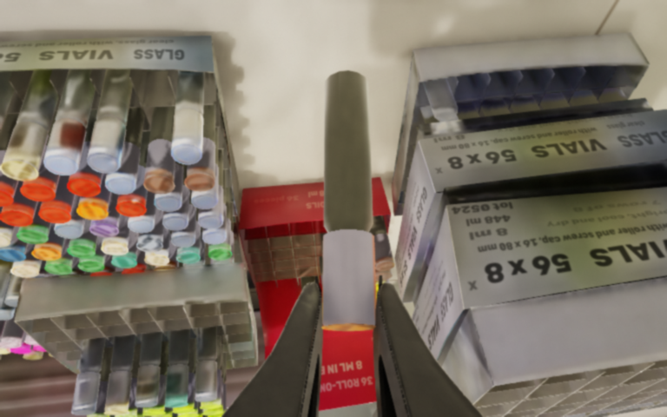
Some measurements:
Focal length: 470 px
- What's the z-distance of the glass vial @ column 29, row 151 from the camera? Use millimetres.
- 226 mm
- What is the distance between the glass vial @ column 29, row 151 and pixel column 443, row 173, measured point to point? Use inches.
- 8.0 in
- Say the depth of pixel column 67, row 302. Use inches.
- 12.1 in
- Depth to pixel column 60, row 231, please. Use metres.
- 0.272 m
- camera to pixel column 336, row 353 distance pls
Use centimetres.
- 44.7 cm
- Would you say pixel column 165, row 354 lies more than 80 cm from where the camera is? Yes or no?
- no
